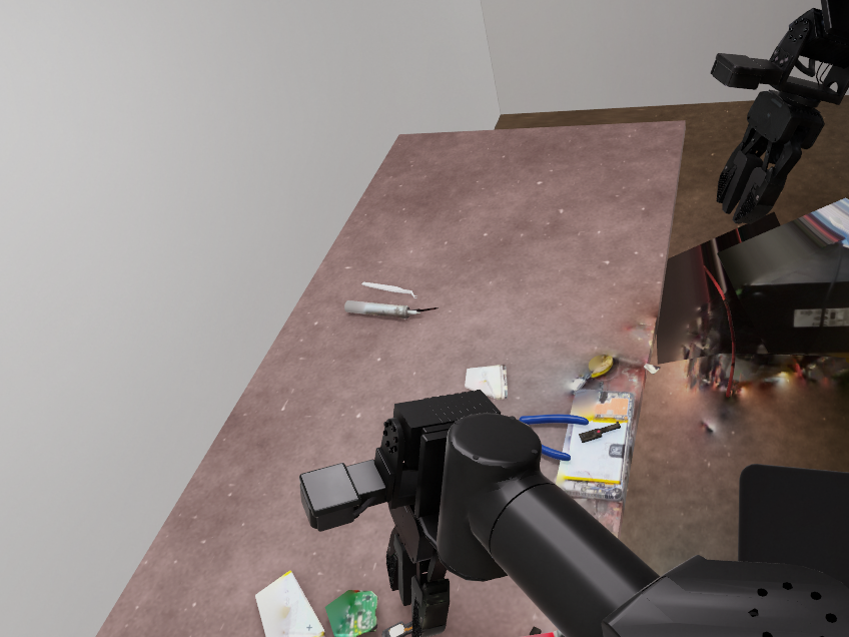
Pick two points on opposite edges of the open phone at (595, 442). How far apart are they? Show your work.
Actual size: about 7.6 cm
Edges: (564, 438), (627, 447)
Size in the image = sqrt((627 - 564)^2 + (447 - 438)^2) = 64 px
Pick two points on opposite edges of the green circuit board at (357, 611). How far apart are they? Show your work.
Actual size: about 5.3 cm
Edges: (329, 620), (376, 606)
Size in the image = sqrt((376 - 329)^2 + (620 - 606)^2) = 49 px
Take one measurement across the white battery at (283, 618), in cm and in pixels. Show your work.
Actual size: about 5.5 cm
Edges: (264, 629), (309, 604)
Size in the image = sqrt((309 - 264)^2 + (629 - 604)^2) = 51 px
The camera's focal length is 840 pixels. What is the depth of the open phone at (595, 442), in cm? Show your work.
Distance from the camera = focal length * actual size / size in the image = 840 * 7.6 / 64 = 99.8 cm
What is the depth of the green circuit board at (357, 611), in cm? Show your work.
Distance from the camera = focal length * actual size / size in the image = 840 * 5.3 / 49 = 90.9 cm
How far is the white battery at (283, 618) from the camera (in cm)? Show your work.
Distance from the camera = focal length * actual size / size in the image = 840 * 5.5 / 51 = 90.6 cm
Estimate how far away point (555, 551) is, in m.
0.581
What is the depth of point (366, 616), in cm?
90.7
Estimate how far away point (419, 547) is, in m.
0.776
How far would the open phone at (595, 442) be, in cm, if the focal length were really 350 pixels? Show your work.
Distance from the camera = focal length * actual size / size in the image = 350 * 7.6 / 64 = 41.6 cm
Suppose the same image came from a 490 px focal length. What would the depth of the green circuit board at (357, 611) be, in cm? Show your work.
Distance from the camera = focal length * actual size / size in the image = 490 * 5.3 / 49 = 53.0 cm
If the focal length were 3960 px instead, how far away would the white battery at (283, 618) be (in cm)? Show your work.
Distance from the camera = focal length * actual size / size in the image = 3960 * 5.5 / 51 = 427.1 cm
